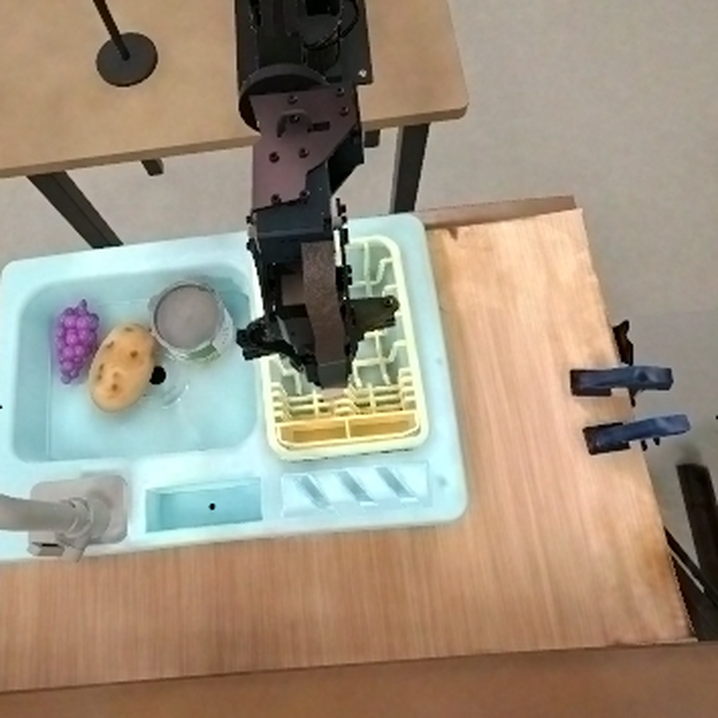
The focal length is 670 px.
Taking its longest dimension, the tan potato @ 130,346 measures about 8 cm.
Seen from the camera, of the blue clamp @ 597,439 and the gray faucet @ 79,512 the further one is the blue clamp.
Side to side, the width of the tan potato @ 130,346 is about 5 cm.
